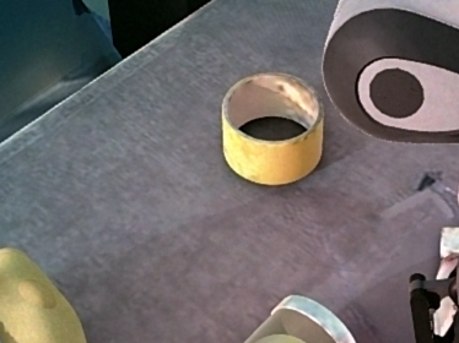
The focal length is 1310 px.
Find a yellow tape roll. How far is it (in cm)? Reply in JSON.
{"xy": [241, 97], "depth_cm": 113.4}
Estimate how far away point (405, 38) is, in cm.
73.5
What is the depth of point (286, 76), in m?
1.13
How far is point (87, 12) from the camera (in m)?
1.44
